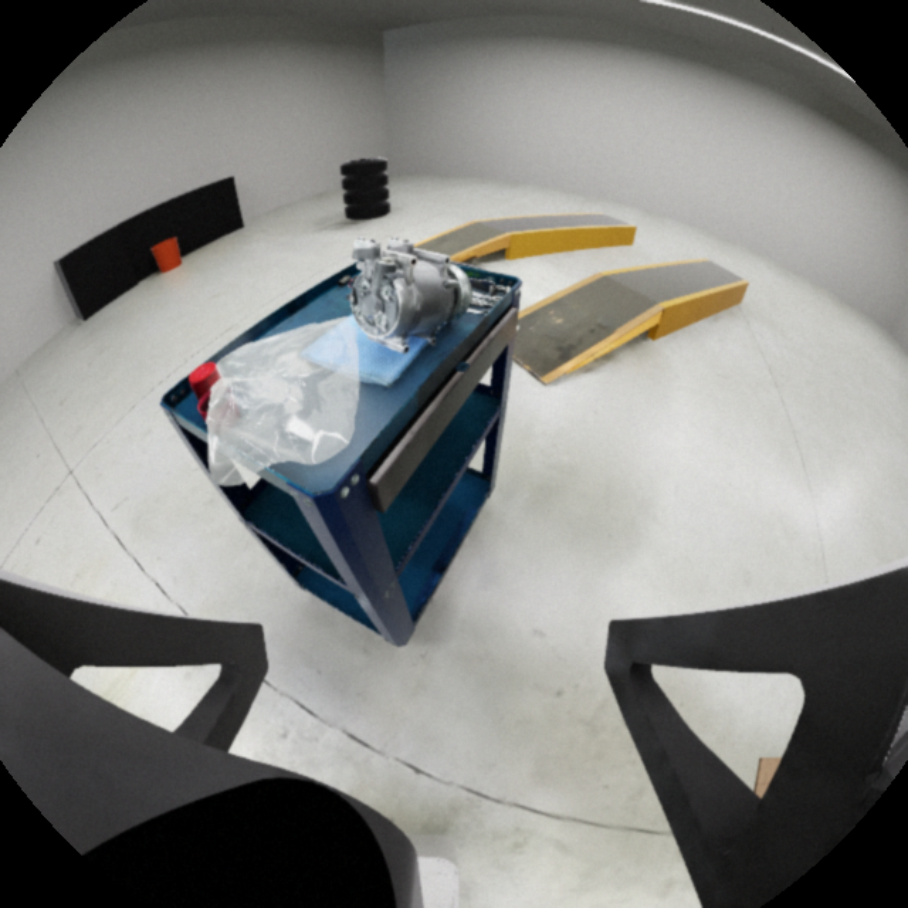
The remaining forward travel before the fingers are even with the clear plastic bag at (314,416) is 0.37 meters.
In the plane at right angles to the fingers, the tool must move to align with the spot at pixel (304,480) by 0.17 meters to the left and 0.04 meters up.
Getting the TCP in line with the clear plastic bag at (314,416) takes 0.17 meters to the left and 0.12 meters up.
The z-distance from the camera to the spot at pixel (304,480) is 0.42 meters.
